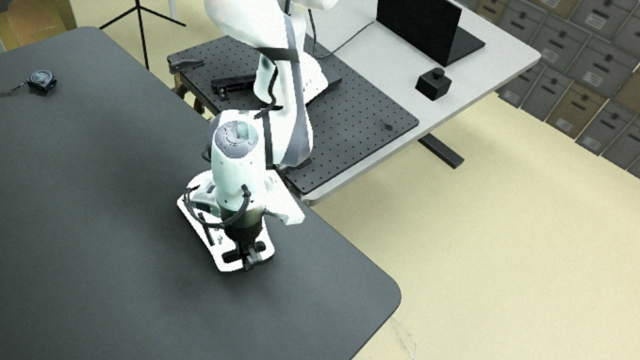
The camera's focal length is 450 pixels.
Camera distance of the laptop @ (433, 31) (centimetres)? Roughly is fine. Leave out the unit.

151

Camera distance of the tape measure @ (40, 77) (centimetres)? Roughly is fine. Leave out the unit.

119

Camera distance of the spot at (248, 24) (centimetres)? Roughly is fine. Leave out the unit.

68

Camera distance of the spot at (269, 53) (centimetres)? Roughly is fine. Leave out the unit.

71

